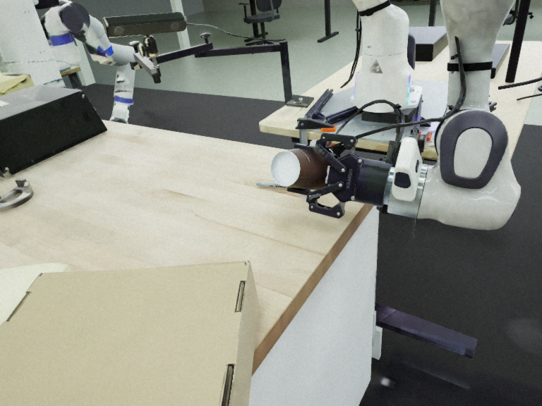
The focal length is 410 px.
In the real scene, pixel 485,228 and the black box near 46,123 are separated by 1115 millimeters, point to point.
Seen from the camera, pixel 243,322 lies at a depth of 483 millimeters.
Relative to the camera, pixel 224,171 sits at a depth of 979 millimeters.
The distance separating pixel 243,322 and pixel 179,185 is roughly 526 millimeters.
